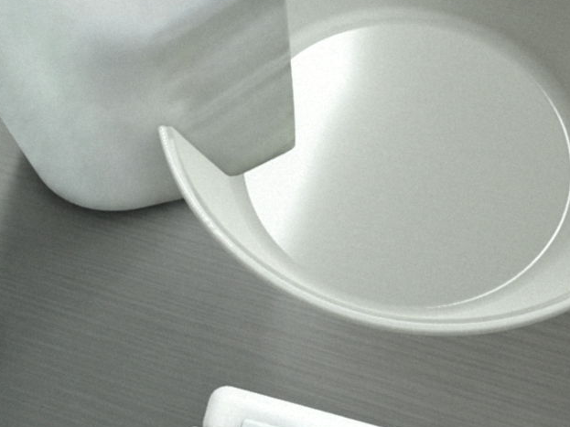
Could you tell me how far apart the point at 207,413 and the white plastic bowl seen at 425,87 really are (inches)? 10.8 inches
Could you tell me how far apart the point at 184,32 and the point at 232,37 really are (inches)? 1.1 inches
Could you tell me how far apart the point at 97,229 and the point at 227,397 really are (inches)? 7.6 inches
Could you tell me how far apart the point at 472,410 and the point at 135,13 really are (inches)? 10.1 inches
From the viewpoint of this shot, is the point at 184,32 under 8 inches away? (yes/no) No
What is the distance between the camera and the point at 135,13 (inches)? 13.2 inches
Distance from camera to the white plastic bowl seen at 425,87: does it exceed 30 inches? (yes/no) No
